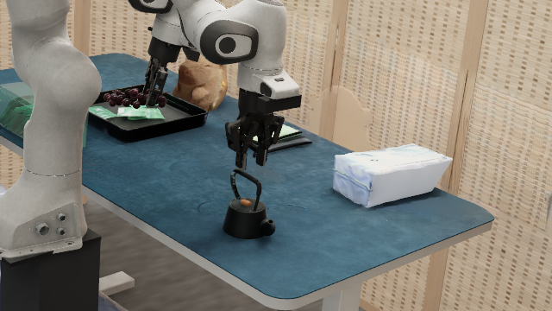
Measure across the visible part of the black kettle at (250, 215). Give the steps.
True span ≈ 12.4 cm
Edge pixels: (247, 239), (256, 178)
Span in the image = √((256 - 247)² + (239 - 178)²) = 62 px
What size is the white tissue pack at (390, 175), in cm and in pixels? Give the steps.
True span ≈ 27.1 cm
Edge pixels: (333, 184), (447, 167)
Span in the image = √((447 - 333)² + (184 - 167)²) = 115 px
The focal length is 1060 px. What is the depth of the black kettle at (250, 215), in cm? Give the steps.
Depth = focal length × true span / span in the image = 1060 × 12.4 / 62 = 212.0 cm
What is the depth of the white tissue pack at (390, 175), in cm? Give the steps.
Depth = focal length × true span / span in the image = 1060 × 27.1 / 115 = 249.8 cm
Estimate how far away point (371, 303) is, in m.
3.27
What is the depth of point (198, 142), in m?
2.61
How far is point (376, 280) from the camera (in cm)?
323.7
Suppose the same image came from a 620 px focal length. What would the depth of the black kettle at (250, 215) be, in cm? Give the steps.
Depth = focal length × true span / span in the image = 620 × 12.4 / 62 = 124.0 cm
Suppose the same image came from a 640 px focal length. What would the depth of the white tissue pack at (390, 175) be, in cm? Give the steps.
Depth = focal length × true span / span in the image = 640 × 27.1 / 115 = 150.8 cm
